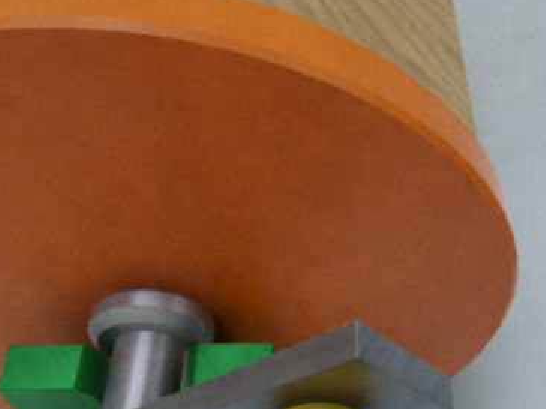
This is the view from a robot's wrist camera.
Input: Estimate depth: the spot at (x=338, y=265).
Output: 11.9 cm or so.
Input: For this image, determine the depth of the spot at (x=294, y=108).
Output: Depth: 9.1 cm.
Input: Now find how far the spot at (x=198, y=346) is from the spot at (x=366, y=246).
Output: Approximately 3.2 cm.
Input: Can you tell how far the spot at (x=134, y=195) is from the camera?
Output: Its depth is about 10.6 cm.
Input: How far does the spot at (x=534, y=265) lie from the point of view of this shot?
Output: About 24.1 cm.
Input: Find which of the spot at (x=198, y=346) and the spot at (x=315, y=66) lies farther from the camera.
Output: It would be the spot at (x=198, y=346).
